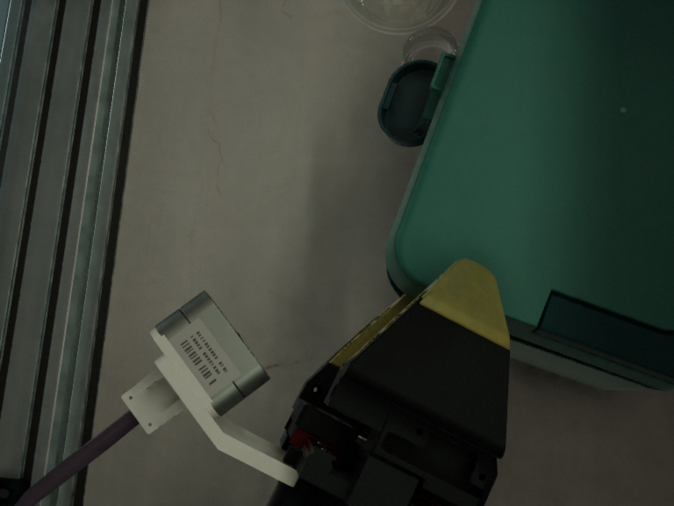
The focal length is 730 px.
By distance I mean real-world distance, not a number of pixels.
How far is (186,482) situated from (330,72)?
300 mm

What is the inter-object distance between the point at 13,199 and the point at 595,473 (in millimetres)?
447

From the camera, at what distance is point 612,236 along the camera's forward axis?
12.31 inches

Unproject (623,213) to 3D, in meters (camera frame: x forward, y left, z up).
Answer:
(0.314, -0.123, 0.017)

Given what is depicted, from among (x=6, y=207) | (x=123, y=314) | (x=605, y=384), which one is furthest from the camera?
(x=6, y=207)

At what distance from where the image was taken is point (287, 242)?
50.7 cm

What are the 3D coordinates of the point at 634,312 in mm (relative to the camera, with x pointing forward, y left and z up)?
(307, -124, -25)

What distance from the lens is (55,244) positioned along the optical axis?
53.7cm

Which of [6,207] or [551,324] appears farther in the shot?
[6,207]

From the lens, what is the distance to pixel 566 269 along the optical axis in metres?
0.311

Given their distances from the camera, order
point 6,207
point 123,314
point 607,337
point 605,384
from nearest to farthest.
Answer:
point 607,337 → point 605,384 → point 123,314 → point 6,207

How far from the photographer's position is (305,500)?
27.0cm

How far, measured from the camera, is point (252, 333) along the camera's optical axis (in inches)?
19.55

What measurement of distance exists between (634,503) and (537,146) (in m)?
0.244

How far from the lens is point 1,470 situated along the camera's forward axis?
504mm

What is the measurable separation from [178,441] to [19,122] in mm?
275

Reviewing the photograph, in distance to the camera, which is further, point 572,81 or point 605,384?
point 605,384

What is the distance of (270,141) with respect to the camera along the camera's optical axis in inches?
20.69

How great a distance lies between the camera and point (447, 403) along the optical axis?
245mm

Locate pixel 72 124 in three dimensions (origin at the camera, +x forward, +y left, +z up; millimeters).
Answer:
(556, 201, 97)

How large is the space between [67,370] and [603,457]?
0.364m

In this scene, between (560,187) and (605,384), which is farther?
(605,384)
